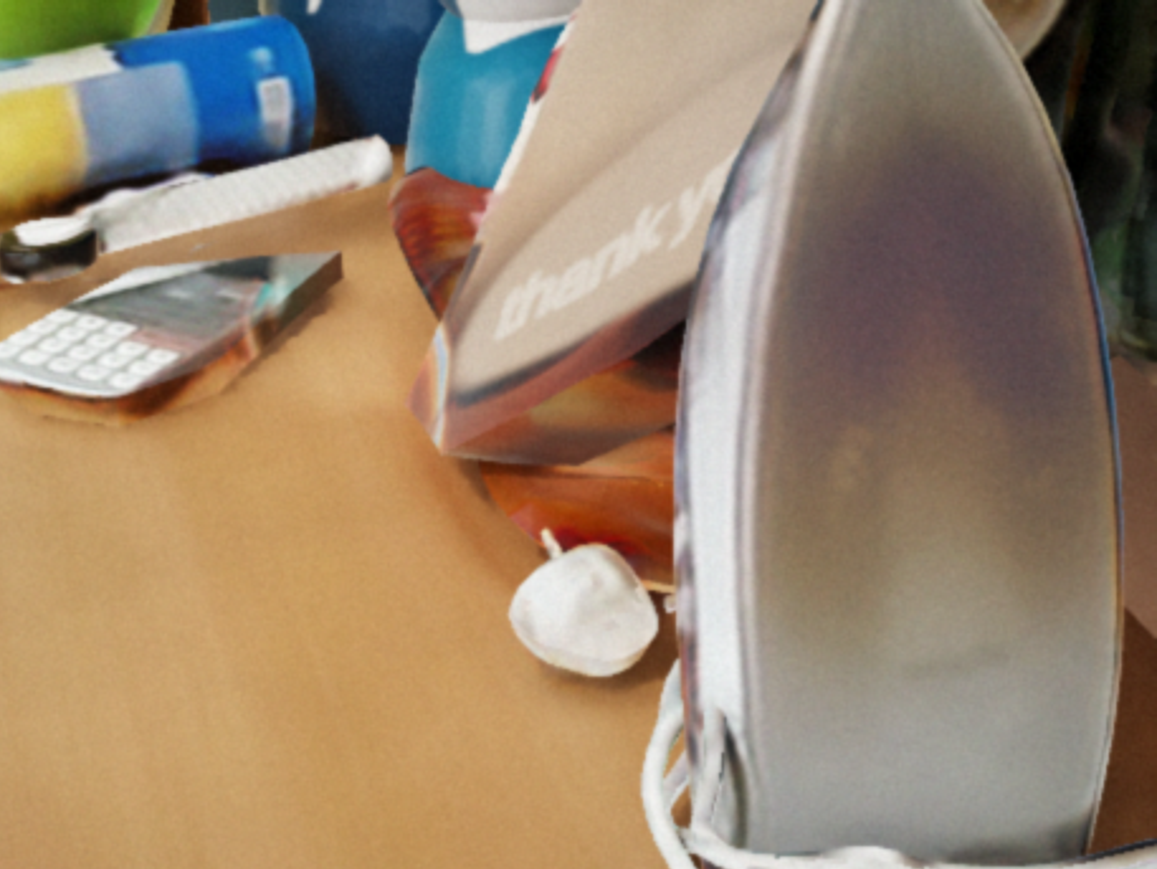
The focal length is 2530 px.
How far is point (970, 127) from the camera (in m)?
0.578
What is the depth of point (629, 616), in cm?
73.6
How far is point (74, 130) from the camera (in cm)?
105.8
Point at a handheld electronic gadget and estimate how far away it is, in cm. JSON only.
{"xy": [203, 343], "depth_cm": 95.4}
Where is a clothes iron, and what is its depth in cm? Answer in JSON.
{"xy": [963, 525], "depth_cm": 60.2}
